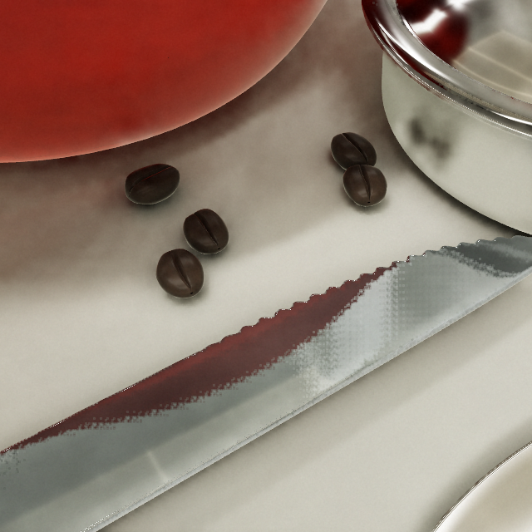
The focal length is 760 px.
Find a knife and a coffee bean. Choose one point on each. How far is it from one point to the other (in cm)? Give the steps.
Knife: at (400, 298), depth ≈ 11.2 cm
Coffee bean: at (145, 180), depth ≈ 14.0 cm
Offset across the image ≈ 5.0 cm
Depth offset = 14.0 − 11.2 = 2.8 cm
Distance = √(offset across the image² + depth offset²) = √(5.0² + 2.8²) = 5.7 cm
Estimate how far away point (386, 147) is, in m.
0.158
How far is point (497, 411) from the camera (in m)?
0.114
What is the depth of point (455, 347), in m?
0.122
